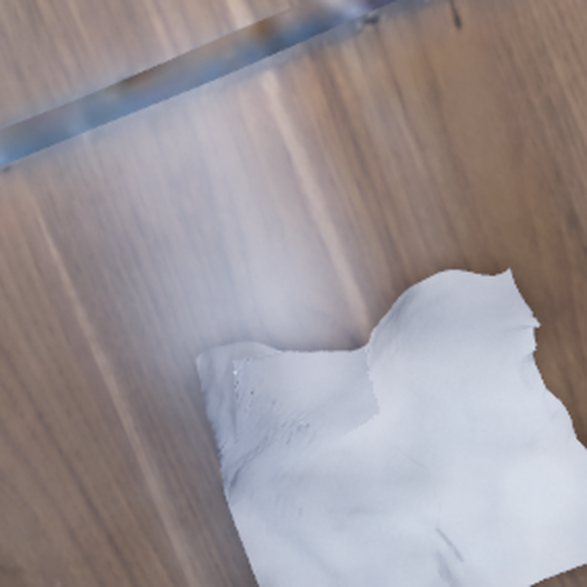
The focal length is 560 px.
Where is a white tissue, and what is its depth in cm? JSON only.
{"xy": [488, 459], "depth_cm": 23.3}
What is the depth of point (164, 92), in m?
0.23
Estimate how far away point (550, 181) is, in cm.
23.5
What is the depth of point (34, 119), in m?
0.23
